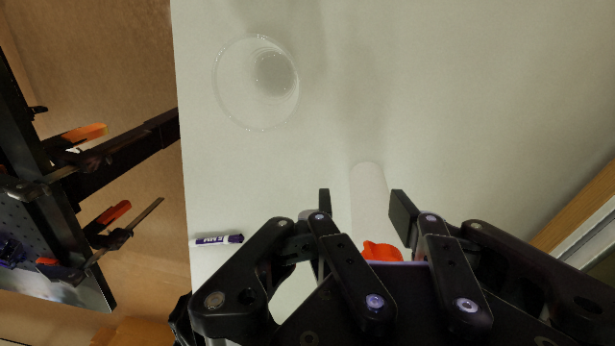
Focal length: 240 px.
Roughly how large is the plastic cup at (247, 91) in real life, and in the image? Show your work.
True size: about 9.8 cm
Edges: (225, 114), (288, 50)
Size in the image = sqrt((288 - 225)^2 + (114 - 50)^2) = 90 px
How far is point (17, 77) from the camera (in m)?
1.201
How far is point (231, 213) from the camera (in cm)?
44.8
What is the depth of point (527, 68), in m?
0.274
